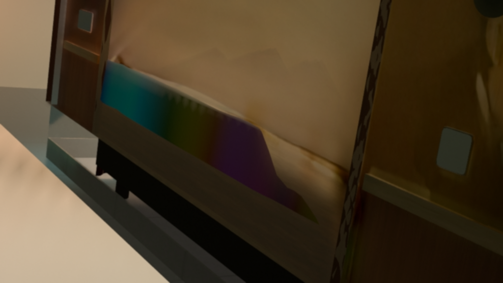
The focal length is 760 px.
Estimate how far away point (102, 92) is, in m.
3.149
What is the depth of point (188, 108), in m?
2.511
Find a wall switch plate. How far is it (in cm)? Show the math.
Location: (456, 154)
Edge pixels: (450, 171), (459, 130)
Size in the image = √((459 − 450)² + (171 − 130)²) = 42 px
Actual size ≈ 8.5 cm
Depth = focal length × actual size ÷ size in the image = 760 × 8.5 ÷ 42 = 153.8 cm
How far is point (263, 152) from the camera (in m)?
2.134
